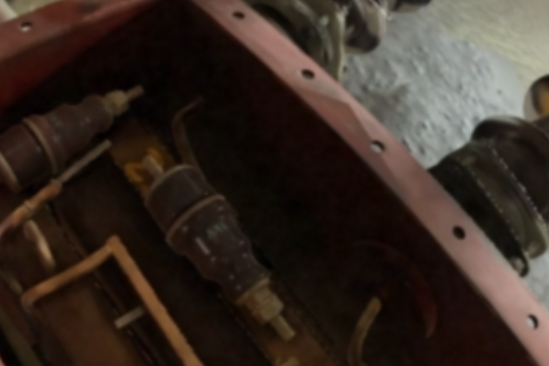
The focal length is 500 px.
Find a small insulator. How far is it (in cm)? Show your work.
Pixel: (196, 237)
Edges: (186, 211), (283, 308)
Span in pixels = sqrt((283 - 186)^2 + (308 - 211)^2) = 137 px
Real span ≈ 9.5 cm
Distance = focal length * real span / span in pixels = 500 * 9.5 / 137 = 34.7 cm
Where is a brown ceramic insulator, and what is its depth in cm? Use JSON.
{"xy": [72, 133], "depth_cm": 38.8}
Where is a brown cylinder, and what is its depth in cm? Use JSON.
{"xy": [15, 154], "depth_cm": 36.1}
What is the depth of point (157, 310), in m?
0.338
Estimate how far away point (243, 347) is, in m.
0.355
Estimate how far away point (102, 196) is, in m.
0.394
